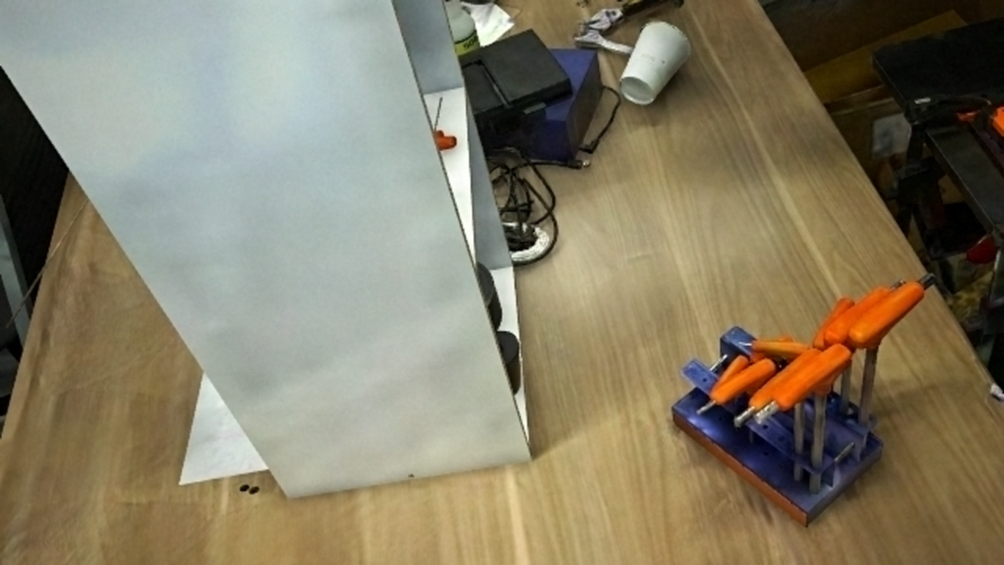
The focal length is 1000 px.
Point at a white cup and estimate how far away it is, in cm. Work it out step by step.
Position in the image: (658, 58)
Opposite edges: (639, 103), (672, 25)
Size in pixels = √((672 - 639)² + (103 - 25)²) = 85 px
Physical size ≈ 12.8 cm
Depth = focal length × physical size / size in pixels = 1000 × 12.8 / 85 = 150.6 cm
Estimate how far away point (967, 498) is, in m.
1.02
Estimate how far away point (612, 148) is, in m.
1.50
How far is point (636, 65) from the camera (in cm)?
151.6
